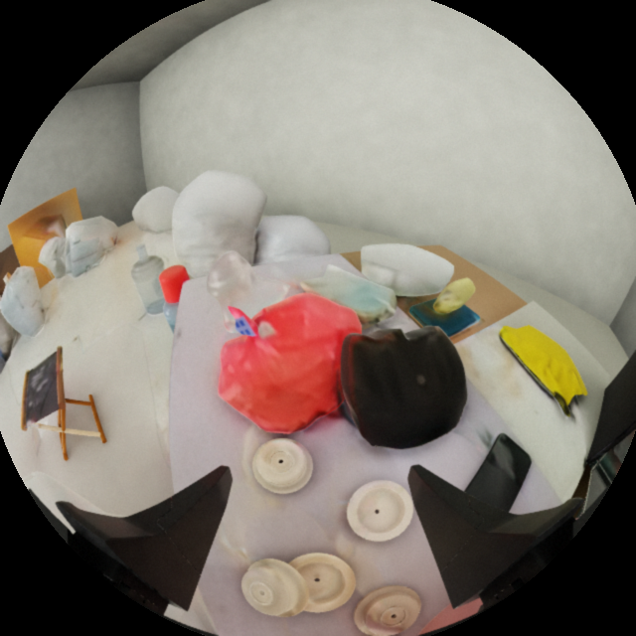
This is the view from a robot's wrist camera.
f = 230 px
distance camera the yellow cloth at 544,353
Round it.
About 37 centimetres.
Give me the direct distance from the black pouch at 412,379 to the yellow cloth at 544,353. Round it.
About 43 centimetres.
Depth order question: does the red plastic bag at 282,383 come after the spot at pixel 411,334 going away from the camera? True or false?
False.
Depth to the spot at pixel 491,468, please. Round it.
About 21 centimetres.
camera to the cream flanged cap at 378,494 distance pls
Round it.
About 20 centimetres.
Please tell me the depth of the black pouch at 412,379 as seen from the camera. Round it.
About 28 centimetres.
